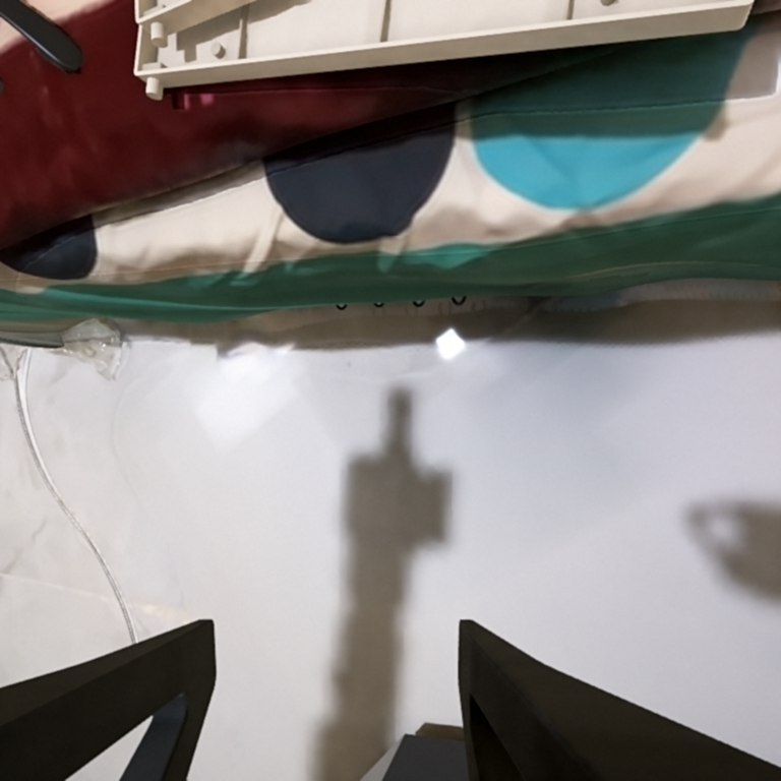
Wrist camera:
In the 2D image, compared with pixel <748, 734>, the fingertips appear higher.
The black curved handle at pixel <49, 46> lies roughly 31.1 cm from the fingertips.
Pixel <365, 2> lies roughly 22.8 cm from the fingertips.
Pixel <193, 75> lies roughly 24.3 cm from the fingertips.
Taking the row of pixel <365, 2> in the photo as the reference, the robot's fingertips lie below it.
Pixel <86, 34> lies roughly 31.0 cm from the fingertips.
